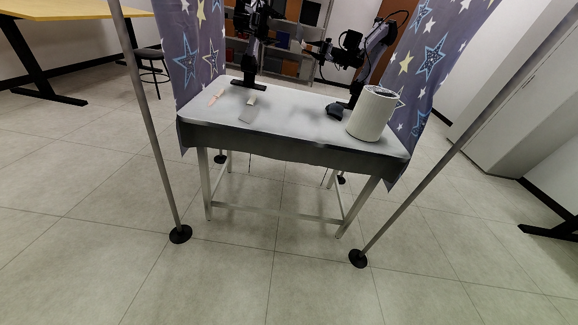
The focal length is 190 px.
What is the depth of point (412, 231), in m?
1.47
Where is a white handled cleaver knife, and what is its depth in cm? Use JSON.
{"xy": [246, 117], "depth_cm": 81.3}
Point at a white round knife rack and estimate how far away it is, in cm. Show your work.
Pixel: (367, 123)
Opposite edges: (359, 140), (383, 88)
Apparent size = √((383 - 359)² + (140 - 88)²) = 57 px
True size ≈ 23.7 cm
Distance from the camera = focal length · true size / apparent size = 190 · 23.7 / 57 = 79.0 cm
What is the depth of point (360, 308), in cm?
101.0
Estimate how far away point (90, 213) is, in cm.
112.2
